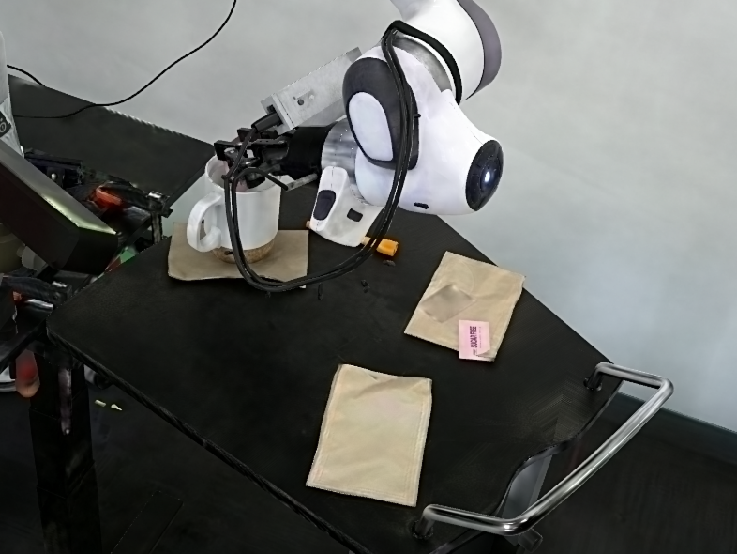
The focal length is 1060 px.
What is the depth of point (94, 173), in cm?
146.4
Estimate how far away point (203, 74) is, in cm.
229.3
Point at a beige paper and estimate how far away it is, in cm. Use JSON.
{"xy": [368, 456], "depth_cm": 105.2}
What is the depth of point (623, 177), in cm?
209.9
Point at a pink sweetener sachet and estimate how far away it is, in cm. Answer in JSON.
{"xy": [470, 333], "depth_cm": 121.1}
